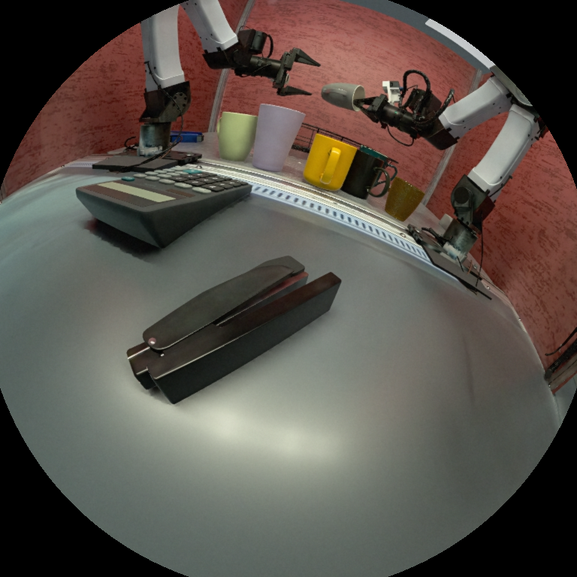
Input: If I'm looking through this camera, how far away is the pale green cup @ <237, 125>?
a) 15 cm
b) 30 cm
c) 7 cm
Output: b)
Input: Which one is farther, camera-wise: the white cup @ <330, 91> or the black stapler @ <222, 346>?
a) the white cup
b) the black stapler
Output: a)
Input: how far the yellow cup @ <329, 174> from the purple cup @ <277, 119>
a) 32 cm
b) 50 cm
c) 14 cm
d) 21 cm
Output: c)
